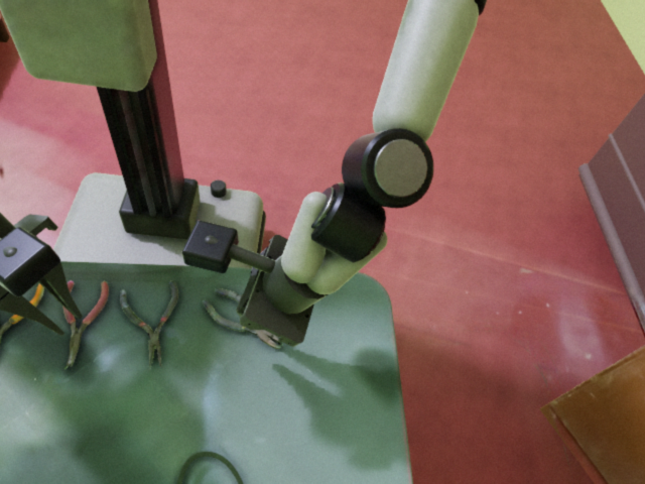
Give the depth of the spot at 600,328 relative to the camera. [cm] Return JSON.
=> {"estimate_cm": 148.4}
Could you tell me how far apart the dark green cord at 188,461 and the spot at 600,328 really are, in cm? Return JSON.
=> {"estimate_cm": 134.2}
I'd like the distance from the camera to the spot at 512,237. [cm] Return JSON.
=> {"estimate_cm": 163.4}
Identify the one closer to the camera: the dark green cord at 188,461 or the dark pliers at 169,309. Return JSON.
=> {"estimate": "dark green cord"}
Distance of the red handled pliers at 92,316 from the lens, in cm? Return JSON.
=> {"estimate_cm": 60.9}
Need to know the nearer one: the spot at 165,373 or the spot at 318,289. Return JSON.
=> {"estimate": "spot at 318,289"}
